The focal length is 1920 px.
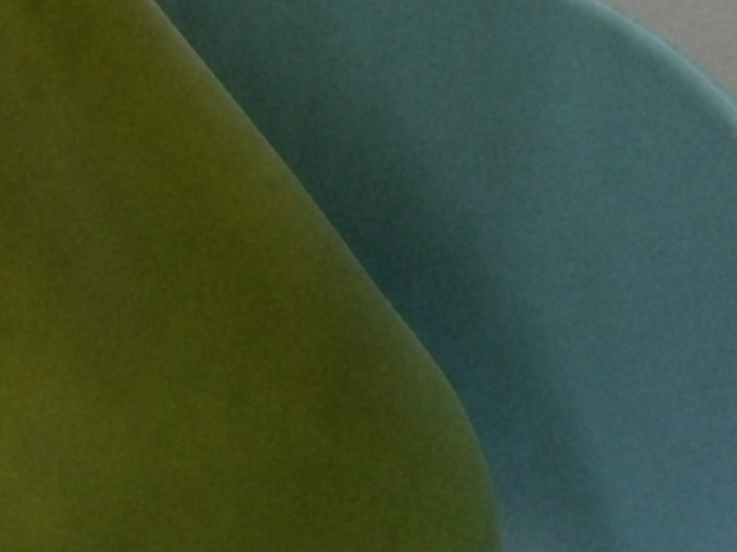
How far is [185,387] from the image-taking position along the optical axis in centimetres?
9.6

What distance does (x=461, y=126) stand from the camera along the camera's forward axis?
0.15m

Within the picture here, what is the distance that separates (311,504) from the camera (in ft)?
0.33

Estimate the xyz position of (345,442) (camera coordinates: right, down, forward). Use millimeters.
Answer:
(-1, 9, 103)

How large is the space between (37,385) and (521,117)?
0.205ft

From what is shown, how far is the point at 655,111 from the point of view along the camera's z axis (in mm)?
132

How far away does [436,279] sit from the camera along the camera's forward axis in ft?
0.52

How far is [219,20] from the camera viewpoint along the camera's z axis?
16.1cm

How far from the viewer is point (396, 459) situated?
107 mm

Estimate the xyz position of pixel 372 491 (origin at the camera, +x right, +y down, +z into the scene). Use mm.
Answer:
(0, 12, 105)

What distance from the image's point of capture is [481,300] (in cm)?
15.5

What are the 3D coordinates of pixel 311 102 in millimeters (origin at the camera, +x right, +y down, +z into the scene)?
(-5, -14, 160)

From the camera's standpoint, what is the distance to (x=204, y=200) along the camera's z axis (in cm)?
10.1
